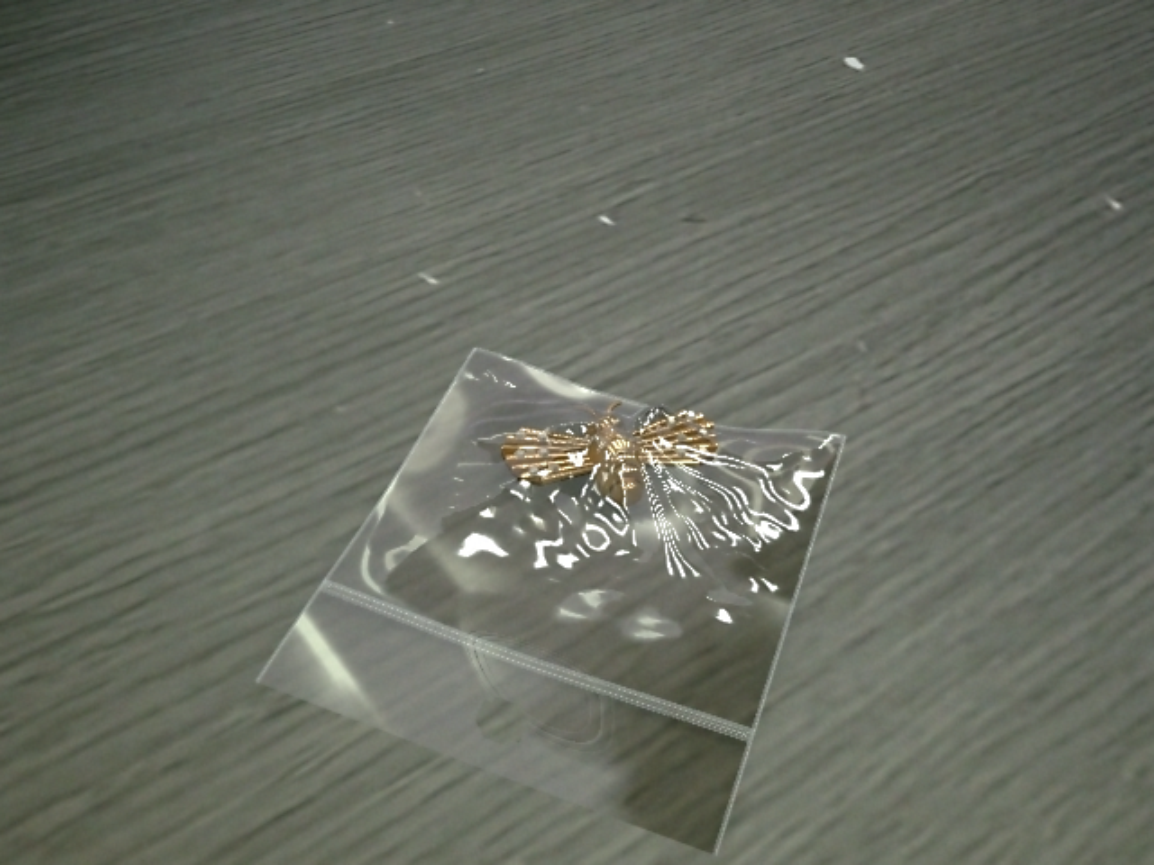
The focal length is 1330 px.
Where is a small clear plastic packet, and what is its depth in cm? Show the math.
Location: (576, 608)
Edges: (368, 516), (782, 645)
Apparent size = √((782 − 368)² + (645 − 516)²) = 434 px
Real size ≈ 5.6 cm
Distance from the camera = focal length × real size / apparent size = 1330 × 5.6 / 434 = 17.2 cm
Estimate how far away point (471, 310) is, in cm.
21.0
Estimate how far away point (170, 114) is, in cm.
24.4
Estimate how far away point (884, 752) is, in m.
0.157
